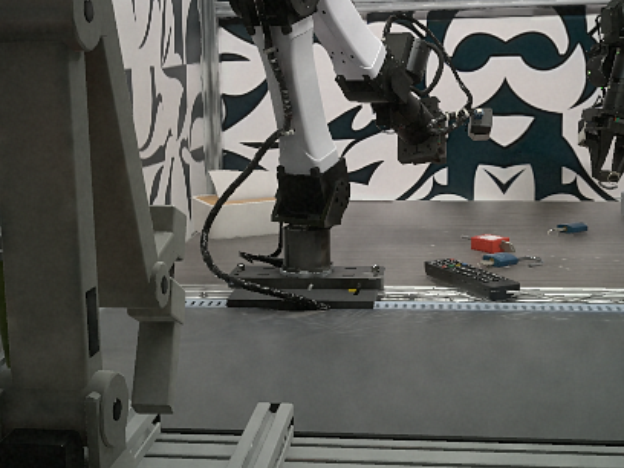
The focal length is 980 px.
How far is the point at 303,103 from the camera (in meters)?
1.20

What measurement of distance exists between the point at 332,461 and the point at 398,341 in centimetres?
29.2

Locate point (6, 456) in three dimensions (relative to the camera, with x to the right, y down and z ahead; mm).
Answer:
(-143, 104, 467)

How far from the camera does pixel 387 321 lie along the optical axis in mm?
1140

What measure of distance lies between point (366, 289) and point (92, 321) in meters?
0.77

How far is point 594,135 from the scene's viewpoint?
1.53 m

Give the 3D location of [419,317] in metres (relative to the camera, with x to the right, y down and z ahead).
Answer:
(0.126, 0.098, 1.156)

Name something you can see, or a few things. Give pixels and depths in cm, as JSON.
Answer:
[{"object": "black remote control", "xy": [485, 286], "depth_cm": 122.1}]

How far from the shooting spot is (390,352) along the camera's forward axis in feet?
3.38

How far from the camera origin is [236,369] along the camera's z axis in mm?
988

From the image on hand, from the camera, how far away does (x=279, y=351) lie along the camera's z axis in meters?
1.04

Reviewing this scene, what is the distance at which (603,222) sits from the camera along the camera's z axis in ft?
5.68

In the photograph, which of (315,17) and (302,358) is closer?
(302,358)

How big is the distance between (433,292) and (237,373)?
38.5 centimetres

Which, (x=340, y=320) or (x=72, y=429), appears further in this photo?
(x=340, y=320)

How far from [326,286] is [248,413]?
395mm

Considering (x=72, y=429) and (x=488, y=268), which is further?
(x=488, y=268)

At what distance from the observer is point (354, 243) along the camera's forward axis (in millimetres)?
1596
